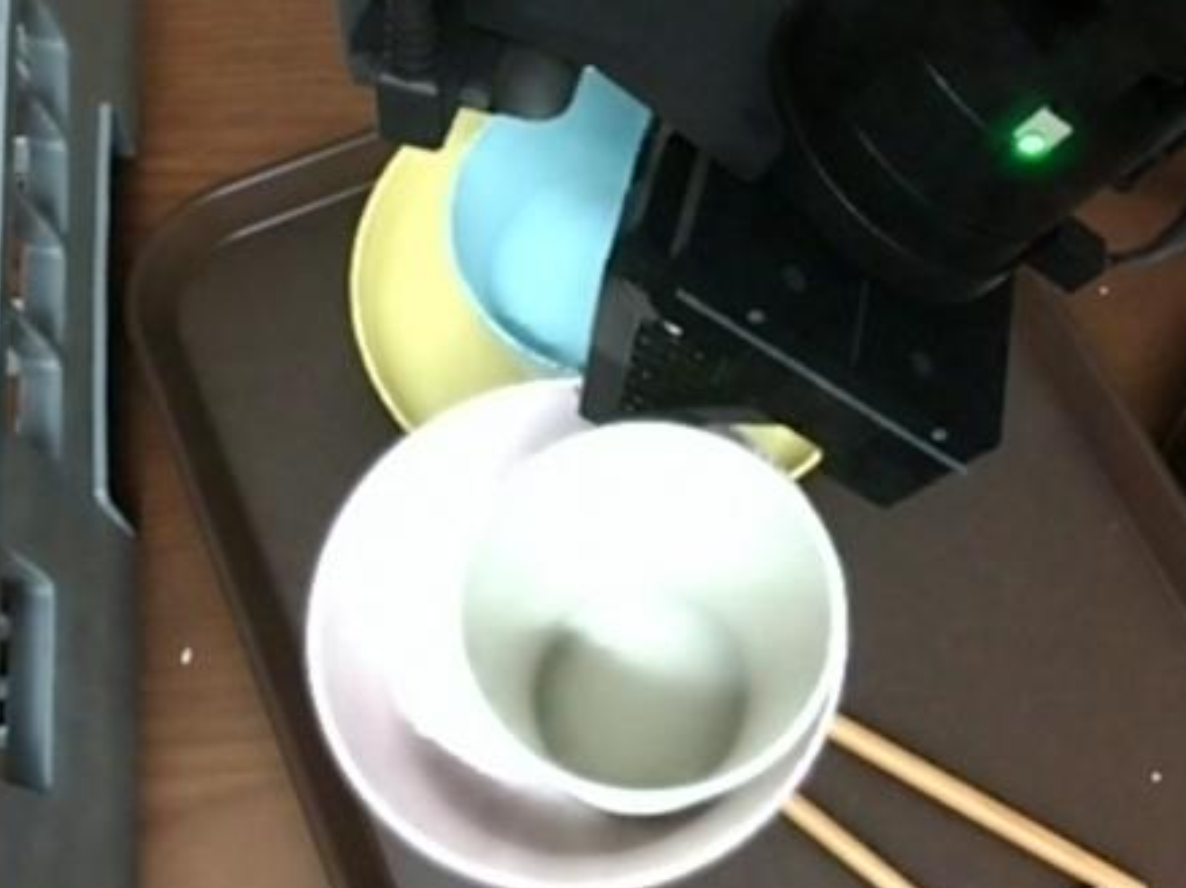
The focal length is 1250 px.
the white cup_width	7.5 cm
the white cup depth estimate	29.4 cm
